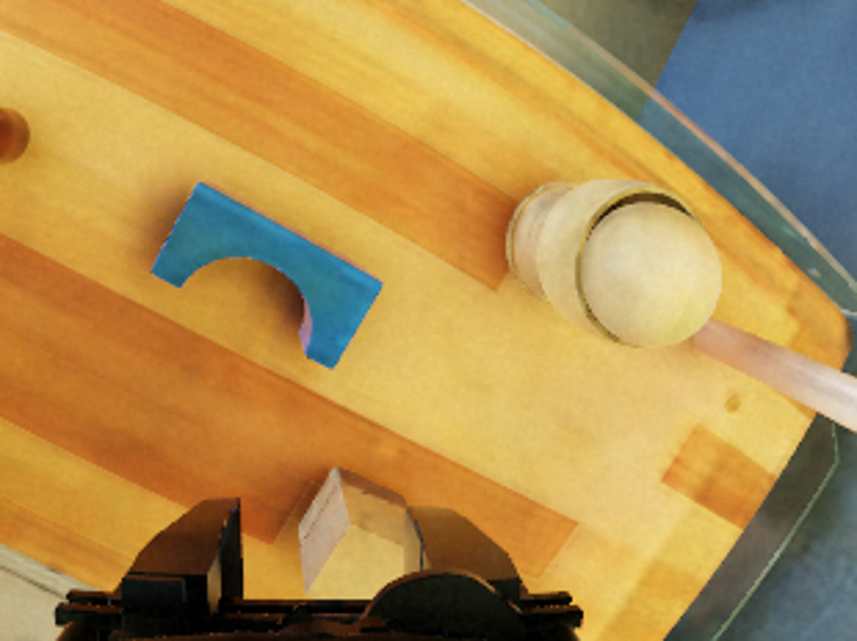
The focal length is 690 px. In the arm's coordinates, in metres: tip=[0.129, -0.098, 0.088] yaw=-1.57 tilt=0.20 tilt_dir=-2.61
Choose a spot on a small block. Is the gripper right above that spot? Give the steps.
Small block: pixel (338, 476)
Going straight down, the gripper lands at: (303, 438)
Gap right in the picture ≈ 0.012 m
Gap up in the picture ≈ -0.010 m
Picture right, in the arm's axes = (cos(yaw), sin(yaw)) = (cos(-1.57), sin(-1.57)) = (0.001, -1.000)
Picture up, in the arm's axes = (-sin(yaw), cos(yaw)) = (1.000, 0.001)
Move = gap right * picture right + gap up * picture up = 0.012 * (0.001, -1.000) + (-0.010) * (1.000, 0.001) = (-0.010, -0.012) m
Goal = tip + move = (0.129, -0.098) + (-0.010, -0.012) = (0.119, -0.110) m
Distance to move = sqrt((-0.010)^2 + (-0.012)^2) = 0.016 m
Lined up (within 0.02 m)? 0.016 < 0.02, so yes
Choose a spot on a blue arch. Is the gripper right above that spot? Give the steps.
Blue arch: pixel (217, 236)
Going straight down, the gripper lands at: (303, 438)
Gap right in the picture ≈ -0.025 m
Gap up in the picture ≈ 0.073 m
Picture right, in the arm's axes = (cos(yaw), sin(yaw)) = (cos(-1.57), sin(-1.57)) = (0.001, -1.000)
Picture up, in the arm's axes = (-sin(yaw), cos(yaw)) = (1.000, 0.001)
Move = gap right * picture right + gap up * picture up = -0.025 * (0.001, -1.000) + 0.073 * (1.000, 0.001) = (0.073, 0.025) m
Goal = tip + move = (0.129, -0.098) + (0.073, 0.025) = (0.202, -0.073) m
Distance to move = sqrt(0.073^2 + 0.025^2) = 0.077 m
Lined up (within 0.02 m)? 0.077 >= 0.02, so no
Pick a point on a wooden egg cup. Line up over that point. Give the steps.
Wooden egg cup: pixel (554, 236)
Going straight down, the gripper lands at: (303, 438)
Gap right in the picture ≈ 0.068 m
Gap up in the picture ≈ 0.074 m
Picture right, in the arm's axes = (cos(yaw), sin(yaw)) = (cos(-1.57), sin(-1.57)) = (0.001, -1.000)
Picture up, in the arm's axes = (-sin(yaw), cos(yaw)) = (1.000, 0.001)
Move = gap right * picture right + gap up * picture up = 0.068 * (0.001, -1.000) + 0.074 * (1.000, 0.001) = (0.074, -0.068) m
Goal = tip + move = (0.129, -0.098) + (0.074, -0.068) = (0.203, -0.166) m
Distance to move = sqrt(0.074^2 + (-0.068)^2) = 0.100 m
Lined up before the move (within 0.02 m)? 0.100 >= 0.02, so no
